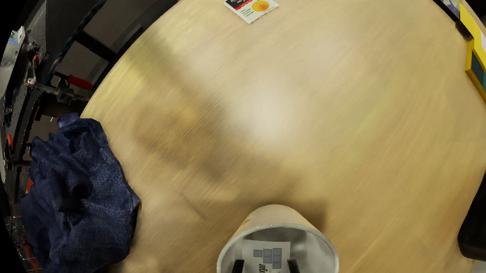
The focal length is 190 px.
What's the sideways correction so the jaws line up with the dark blue cloth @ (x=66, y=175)?

286 mm left or so.

Which direction, up or down in its own view, must the hand go to point right at the dark blue cloth?

Should be up.

How far does the hand need to go straight ahead to be even with the dark blue cloth?

Approximately 30 mm.

